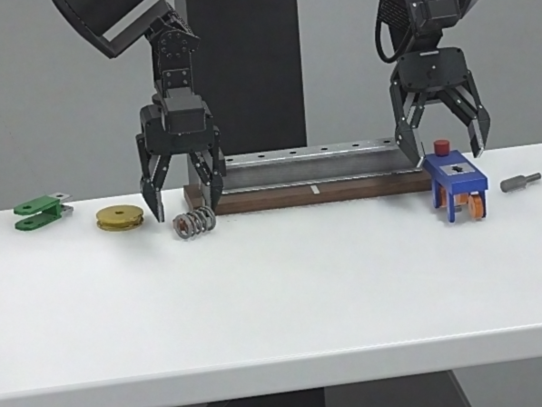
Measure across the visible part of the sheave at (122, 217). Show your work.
Physical size ≈ 5.2 cm
Edge pixels: (98, 220), (142, 216)
Size in pixels = √((142 - 98)² + (220 - 216)²) = 44 px
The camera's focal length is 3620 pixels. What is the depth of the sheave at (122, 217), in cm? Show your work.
Distance from the camera = focal length × physical size / size in pixels = 3620 × 5.2 / 44 = 427.8 cm
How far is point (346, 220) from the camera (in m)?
4.221
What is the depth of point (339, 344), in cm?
384.2
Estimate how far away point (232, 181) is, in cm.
428.8
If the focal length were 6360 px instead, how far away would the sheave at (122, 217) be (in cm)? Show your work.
Distance from the camera = focal length × physical size / size in pixels = 6360 × 5.2 / 44 = 751.6 cm
